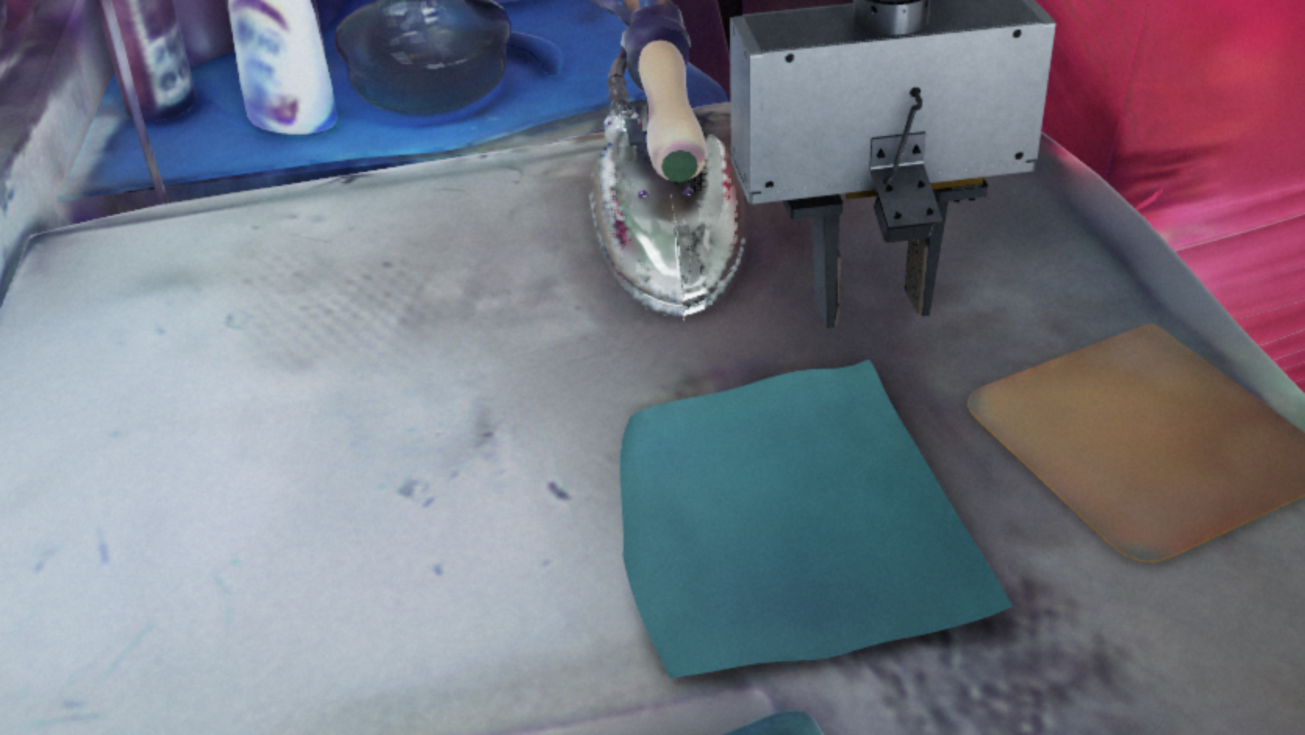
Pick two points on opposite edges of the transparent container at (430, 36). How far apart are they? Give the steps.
Real span ≈ 15.0 cm
Endpoints: (341, 22), (505, 48)
Span in pixels = √((505 − 341)² + (48 − 22)²) = 166 px
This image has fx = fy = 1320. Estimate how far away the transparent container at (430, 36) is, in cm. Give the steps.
Depth = focal length × real span ÷ span in pixels = 1320 × 15.0 ÷ 166 = 119.3 cm
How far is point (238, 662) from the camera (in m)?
0.655
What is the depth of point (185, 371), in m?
0.851
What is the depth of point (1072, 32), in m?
1.432
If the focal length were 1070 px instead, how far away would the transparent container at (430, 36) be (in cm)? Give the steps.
Depth = focal length × real span ÷ span in pixels = 1070 × 15.0 ÷ 166 = 96.7 cm
